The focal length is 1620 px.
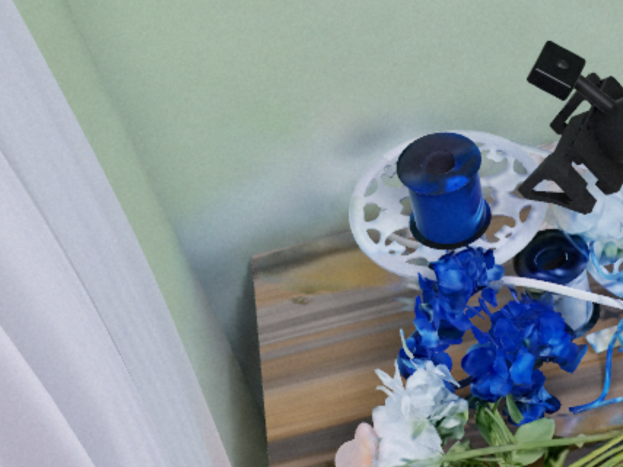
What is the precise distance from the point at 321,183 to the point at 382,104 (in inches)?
5.53

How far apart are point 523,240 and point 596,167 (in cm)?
20.9

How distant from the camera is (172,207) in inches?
77.67

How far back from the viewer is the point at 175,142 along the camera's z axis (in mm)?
1896

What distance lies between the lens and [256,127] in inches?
74.45

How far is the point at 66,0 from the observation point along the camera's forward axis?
5.691ft

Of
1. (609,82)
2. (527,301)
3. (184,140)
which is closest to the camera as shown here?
(609,82)

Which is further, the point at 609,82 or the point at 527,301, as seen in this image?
the point at 527,301

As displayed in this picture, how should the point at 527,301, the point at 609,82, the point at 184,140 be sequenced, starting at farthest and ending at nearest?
the point at 184,140 > the point at 527,301 > the point at 609,82

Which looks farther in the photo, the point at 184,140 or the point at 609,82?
the point at 184,140

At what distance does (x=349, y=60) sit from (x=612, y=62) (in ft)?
1.003

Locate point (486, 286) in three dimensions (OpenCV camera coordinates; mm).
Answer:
(183, 56, 1684)

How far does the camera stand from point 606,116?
4.933 feet

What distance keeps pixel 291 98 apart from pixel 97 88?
0.229m

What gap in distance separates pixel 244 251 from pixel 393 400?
0.469m

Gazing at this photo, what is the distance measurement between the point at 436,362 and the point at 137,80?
478mm

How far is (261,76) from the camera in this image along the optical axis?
6.024ft

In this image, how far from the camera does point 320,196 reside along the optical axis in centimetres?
198.1

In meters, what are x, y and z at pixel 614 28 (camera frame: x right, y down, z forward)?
(0.343, -0.231, 1.832)

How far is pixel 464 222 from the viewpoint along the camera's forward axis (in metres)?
1.690

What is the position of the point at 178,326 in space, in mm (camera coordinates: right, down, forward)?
(-155, 108, 1886)

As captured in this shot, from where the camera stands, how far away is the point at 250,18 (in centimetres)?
177.5
